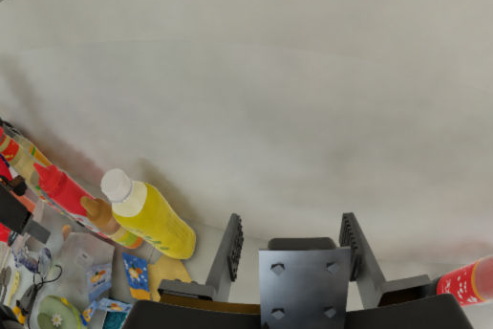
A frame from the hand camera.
Prompt: Estimate the sideways and vertical offset of the blue snack packet at pixel 101,273 from the gripper's line of sight.
Response: Left by 302 mm, then down by 197 mm

Prompt: By how much should the gripper move forward to bring its tips level with the yellow drink bottle at pixel 163,228?
Response: Approx. 88 mm

Prompt: Must the end effector translate rightward to align with the yellow drink bottle at pixel 163,228? Yes or no?
Response: No

Prompt: In image space from the wrist cam, does the gripper go up or down toward the yellow drink bottle at pixel 163,228?
Response: Down

Prompt: How far ahead along the tool axis is the blue snack packet at pixel 101,273 from the TCP?
Response: Approx. 80 mm

